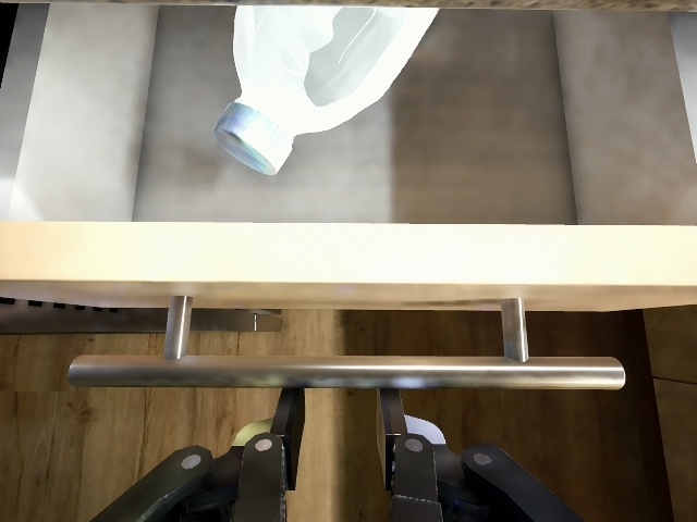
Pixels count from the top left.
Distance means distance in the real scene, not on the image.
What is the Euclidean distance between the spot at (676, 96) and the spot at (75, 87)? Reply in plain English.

Around 9.3 in.

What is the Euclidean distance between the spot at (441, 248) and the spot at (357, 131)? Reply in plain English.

Around 4.8 in.

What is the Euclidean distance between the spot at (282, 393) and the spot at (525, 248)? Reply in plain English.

Around 3.9 in.

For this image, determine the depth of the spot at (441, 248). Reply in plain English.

Maybe 4.1 in.

